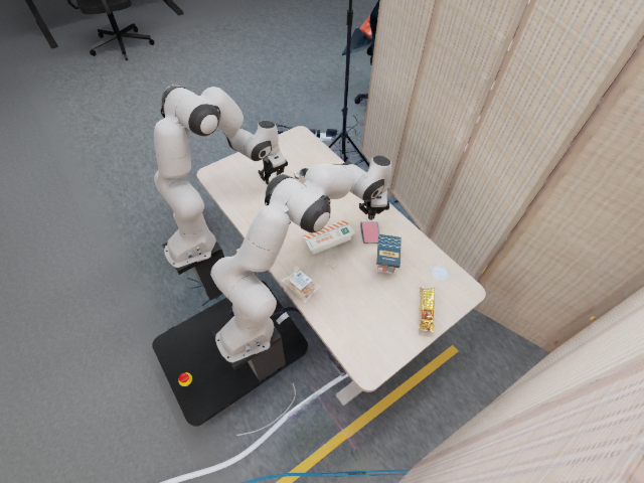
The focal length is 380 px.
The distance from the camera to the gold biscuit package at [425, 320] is 1.49 m.
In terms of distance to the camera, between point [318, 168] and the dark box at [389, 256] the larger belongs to the dark box at [389, 256].
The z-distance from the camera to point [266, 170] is 1.78 m.
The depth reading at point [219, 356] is 2.01 m.
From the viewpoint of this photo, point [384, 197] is 1.50 m away.
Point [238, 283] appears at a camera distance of 1.16 m.
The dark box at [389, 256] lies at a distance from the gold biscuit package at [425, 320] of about 0.29 m.
